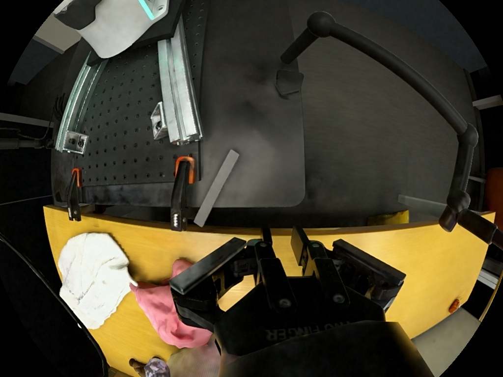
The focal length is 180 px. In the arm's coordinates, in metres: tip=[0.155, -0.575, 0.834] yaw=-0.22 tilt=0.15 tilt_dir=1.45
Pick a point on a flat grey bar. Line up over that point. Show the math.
Flat grey bar: at (205, 204)
Where the gripper would land: (259, 182)
Gap right in the picture ~ -0.097 m
Gap up in the picture ~ 0.004 m
Picture right, in the arm's axes = (cos(yaw), sin(yaw)) = (cos(-0.22), sin(-0.22)) = (0.976, -0.218)
Picture up, in the arm's axes = (-sin(yaw), cos(yaw)) = (0.218, 0.976)
Move = gap right * picture right + gap up * picture up = -0.097 * (0.976, -0.218) + 0.004 * (0.218, 0.976) = (-0.094, 0.025) m
New position = tip + move = (0.155, -0.575) + (-0.094, 0.025) = (0.061, -0.550) m
Length of the move = sqrt((-0.094)**2 + 0.025**2) = 0.097 m
Lined up before the move (within 0.02 m)? 0.097 >= 0.02, so no
